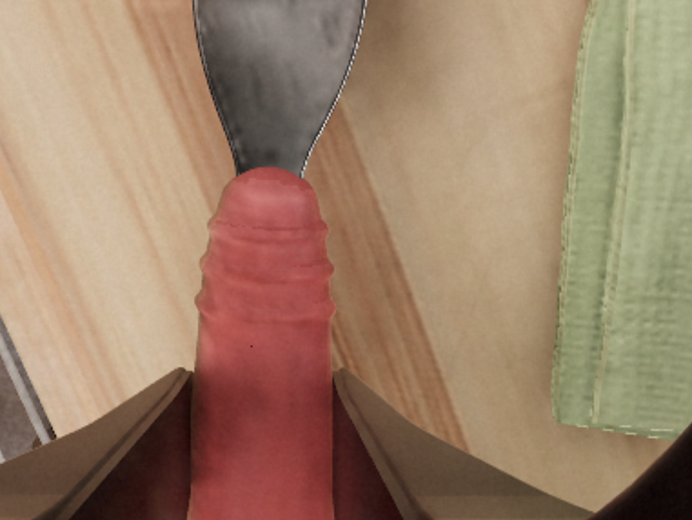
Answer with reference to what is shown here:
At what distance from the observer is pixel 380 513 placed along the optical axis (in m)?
0.077

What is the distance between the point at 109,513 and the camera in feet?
0.249

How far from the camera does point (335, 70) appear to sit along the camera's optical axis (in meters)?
0.117

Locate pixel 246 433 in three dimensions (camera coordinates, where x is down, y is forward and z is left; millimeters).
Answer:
(23, 120, 14)

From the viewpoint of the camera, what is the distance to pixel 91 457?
78 millimetres

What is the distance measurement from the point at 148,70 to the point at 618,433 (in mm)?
114

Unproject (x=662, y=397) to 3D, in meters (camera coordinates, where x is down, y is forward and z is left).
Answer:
(0.024, 0.160, -0.056)

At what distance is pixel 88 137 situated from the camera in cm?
15.6

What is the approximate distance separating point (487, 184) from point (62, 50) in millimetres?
83

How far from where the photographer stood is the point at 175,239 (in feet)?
0.532

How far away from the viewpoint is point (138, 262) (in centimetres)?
16.4

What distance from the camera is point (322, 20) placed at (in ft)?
0.380

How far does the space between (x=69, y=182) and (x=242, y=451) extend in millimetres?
68

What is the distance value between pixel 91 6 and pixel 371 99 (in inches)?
2.14
